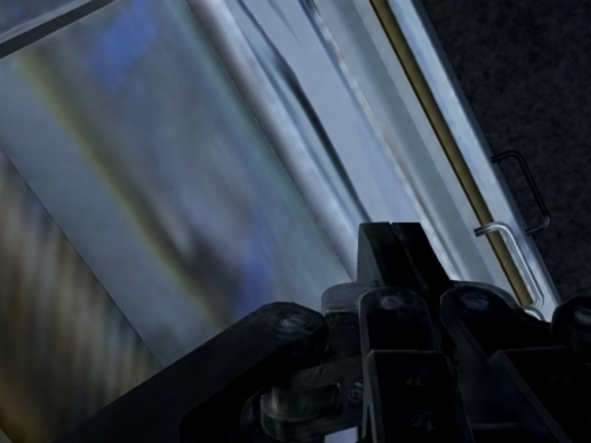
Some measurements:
Is the camera closer to point (176, 162) than to point (425, 171)? Write 1 for yes and 0 for no.
1
If I'm looking through this camera, how far away is point (273, 365)? Use mm.
109 millimeters.
Looking at this photo, what's the depth of point (447, 240)? Use mm.
479 millimeters.
Please tell me whether point (262, 67) or point (58, 83) is farther from the camera.
Point (262, 67).
Can you measure point (58, 83) to point (176, 162)? Use mm.
45 millimeters.
Are the camera and point (33, 273) less than 200 millimeters apart? Write 1 for yes and 0 for no.
1
